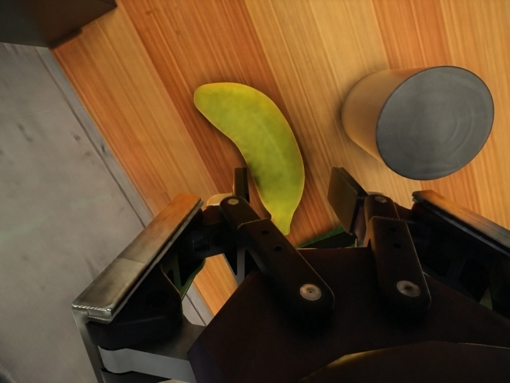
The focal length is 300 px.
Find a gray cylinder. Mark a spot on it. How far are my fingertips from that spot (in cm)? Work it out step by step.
Where the fingertips would meet: at (287, 180), depth ≈ 17.1 cm
Gray cylinder: at (444, 123), depth ≈ 11.3 cm
Forward = object depth - fingertip depth = 11.3 - 17.1 = -5.8 cm
Right of the fingertips ≈ 5.3 cm
Down from the fingertips ≈ -1.9 cm
Total distance = √(forward² + right² + down²) = √((-5.8)² + 5.3² + (-1.9)²) = 8.1 cm
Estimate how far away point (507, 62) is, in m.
0.158
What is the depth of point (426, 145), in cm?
11.6
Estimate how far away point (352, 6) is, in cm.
15.2
